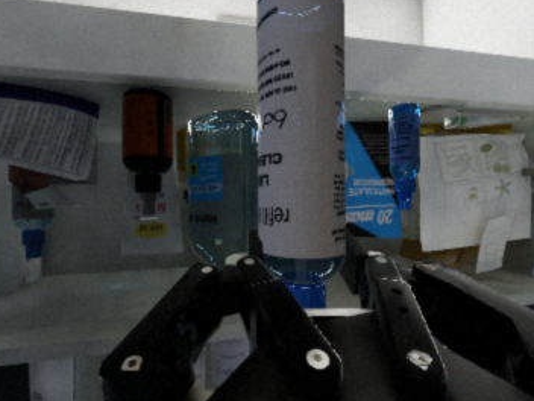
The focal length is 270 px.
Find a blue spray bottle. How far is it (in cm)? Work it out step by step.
Pixel: (402, 152)
Opposite edges: (403, 103), (405, 179)
Size in pixels = sqrt((405 - 403)^2 + (179 - 103)^2) = 76 px
Real size: about 8.7 cm
Distance = focal length * real size / size in pixels = 270 * 8.7 / 76 = 30.9 cm
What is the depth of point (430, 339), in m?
0.074
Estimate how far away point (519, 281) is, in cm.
40.5
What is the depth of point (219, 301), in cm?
11.4
